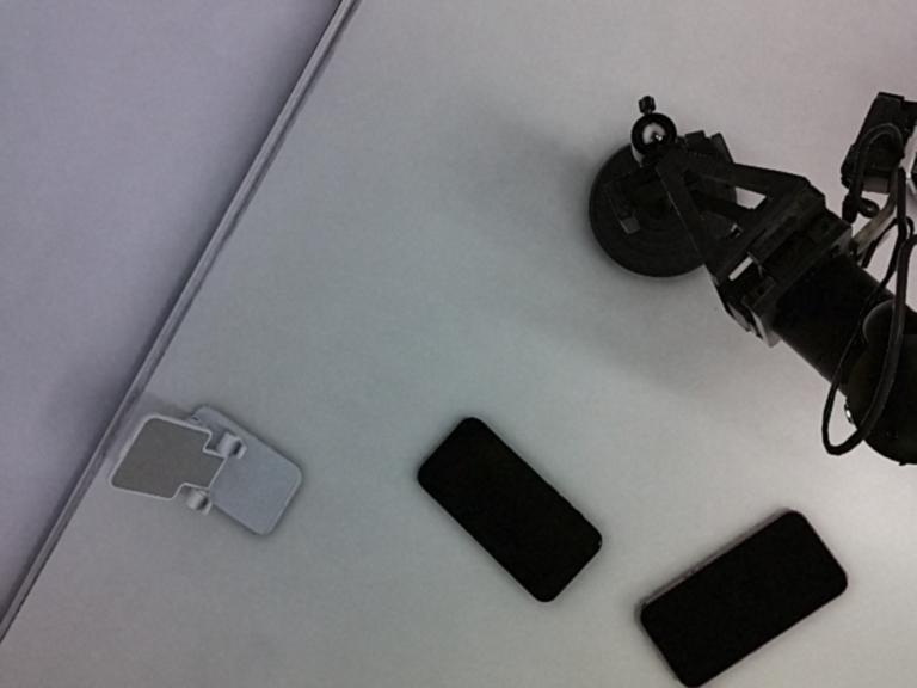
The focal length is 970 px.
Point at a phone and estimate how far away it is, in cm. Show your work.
Location: (688, 620)
Opposite edges: (660, 653), (825, 544)
Span in the image = sqrt((825 - 660)**2 + (653 - 544)**2) = 198 px
Actual span ~ 14.6 cm
Distance = focal length * actual span / span in the image = 970 * 14.6 / 198 = 71.5 cm
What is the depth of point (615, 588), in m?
0.75
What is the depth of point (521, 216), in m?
0.79
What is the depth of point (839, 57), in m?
0.75
